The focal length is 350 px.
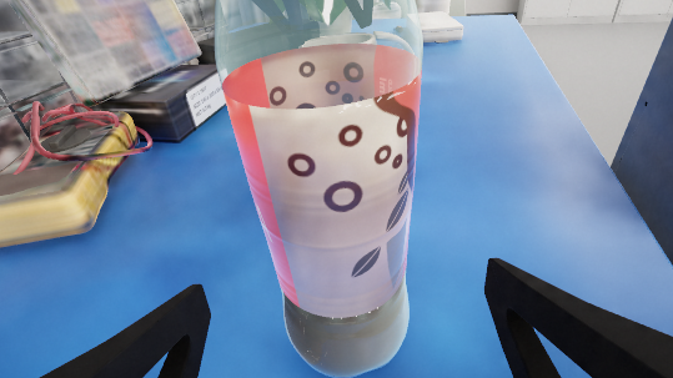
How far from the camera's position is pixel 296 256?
4.94 inches

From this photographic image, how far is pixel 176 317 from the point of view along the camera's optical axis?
95 mm

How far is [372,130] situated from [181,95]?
371mm

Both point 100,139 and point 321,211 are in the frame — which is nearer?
point 321,211

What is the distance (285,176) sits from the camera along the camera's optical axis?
0.103 metres

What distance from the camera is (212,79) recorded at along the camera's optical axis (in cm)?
45.7

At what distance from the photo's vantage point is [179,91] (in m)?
0.400

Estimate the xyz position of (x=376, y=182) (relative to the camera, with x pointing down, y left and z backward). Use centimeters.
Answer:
(-0.2, -1.2, -10.6)

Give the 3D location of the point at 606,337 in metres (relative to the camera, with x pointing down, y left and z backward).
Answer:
(0.026, -0.047, -0.062)

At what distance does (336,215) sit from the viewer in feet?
0.358

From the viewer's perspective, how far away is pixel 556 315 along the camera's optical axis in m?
0.075

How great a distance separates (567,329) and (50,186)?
33.2 centimetres

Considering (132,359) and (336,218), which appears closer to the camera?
(132,359)

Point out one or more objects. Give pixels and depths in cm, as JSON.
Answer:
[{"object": "clear organizer case", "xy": [114, 43], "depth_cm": 39.2}, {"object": "yellow multimeter", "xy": [71, 203], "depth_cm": 26.5}, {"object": "bottle", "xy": [332, 120], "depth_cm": 9.0}, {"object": "white flat box", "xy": [445, 23], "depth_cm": 71.1}]

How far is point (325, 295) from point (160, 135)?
352mm

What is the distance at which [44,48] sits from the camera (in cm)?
34.4

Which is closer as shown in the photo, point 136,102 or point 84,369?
point 84,369

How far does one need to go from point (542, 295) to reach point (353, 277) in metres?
0.064
